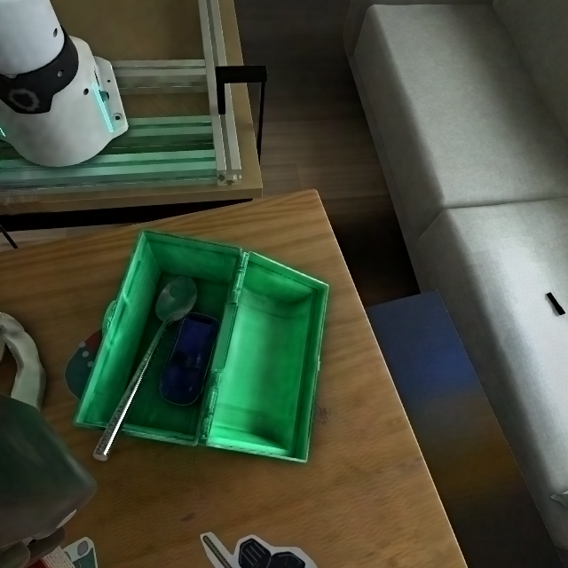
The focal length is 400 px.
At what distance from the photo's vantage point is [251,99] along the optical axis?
5.671 ft

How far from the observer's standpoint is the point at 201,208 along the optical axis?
27.15 inches

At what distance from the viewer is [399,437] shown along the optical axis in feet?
1.03

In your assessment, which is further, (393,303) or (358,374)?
(393,303)

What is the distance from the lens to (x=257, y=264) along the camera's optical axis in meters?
0.31

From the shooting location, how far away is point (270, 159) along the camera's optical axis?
5.283ft

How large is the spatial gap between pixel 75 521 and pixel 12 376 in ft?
0.38

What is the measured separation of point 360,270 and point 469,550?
894 mm

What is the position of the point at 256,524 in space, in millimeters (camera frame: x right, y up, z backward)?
(-19, -170, -282)

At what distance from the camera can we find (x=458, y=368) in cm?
89.1

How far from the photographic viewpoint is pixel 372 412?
32.0cm

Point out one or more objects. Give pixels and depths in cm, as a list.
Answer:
- silver spoon (169, 310): 32.9 cm

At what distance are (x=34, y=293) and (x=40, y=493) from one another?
318 millimetres

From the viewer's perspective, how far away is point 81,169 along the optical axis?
58.7cm

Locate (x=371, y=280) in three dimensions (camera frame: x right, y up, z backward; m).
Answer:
(0.315, 0.011, -1.439)

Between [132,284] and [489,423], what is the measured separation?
2.754ft

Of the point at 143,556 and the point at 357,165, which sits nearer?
the point at 143,556

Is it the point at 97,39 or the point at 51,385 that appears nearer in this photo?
the point at 51,385
